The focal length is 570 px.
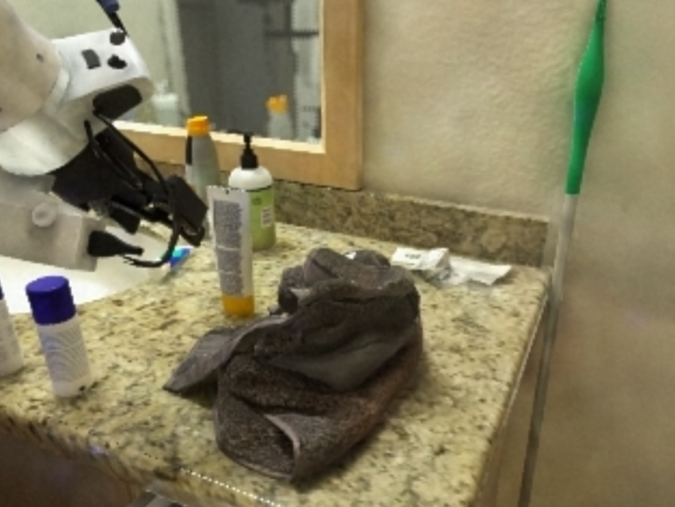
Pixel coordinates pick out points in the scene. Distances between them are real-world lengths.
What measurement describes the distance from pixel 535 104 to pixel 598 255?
0.782 ft

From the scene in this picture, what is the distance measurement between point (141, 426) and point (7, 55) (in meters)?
0.335

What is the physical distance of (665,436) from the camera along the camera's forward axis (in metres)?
0.865

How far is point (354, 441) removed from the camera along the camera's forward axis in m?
0.497

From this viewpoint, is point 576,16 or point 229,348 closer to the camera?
point 229,348

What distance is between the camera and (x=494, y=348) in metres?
0.647

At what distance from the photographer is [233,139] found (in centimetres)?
101.2

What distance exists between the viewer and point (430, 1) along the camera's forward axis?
0.795m

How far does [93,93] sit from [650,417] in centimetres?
88.9

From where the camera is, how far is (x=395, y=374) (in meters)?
0.567

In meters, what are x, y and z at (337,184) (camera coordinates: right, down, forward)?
(0.007, -0.113, 0.945)

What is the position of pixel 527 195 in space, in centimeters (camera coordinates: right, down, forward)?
(28.7, -8.5, 82.9)

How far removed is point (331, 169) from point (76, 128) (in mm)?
560

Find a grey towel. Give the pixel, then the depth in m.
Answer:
(326,341), 0.524 m

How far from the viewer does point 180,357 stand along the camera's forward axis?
25.43 inches

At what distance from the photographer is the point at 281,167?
983 mm

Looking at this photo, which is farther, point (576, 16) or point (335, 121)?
point (335, 121)
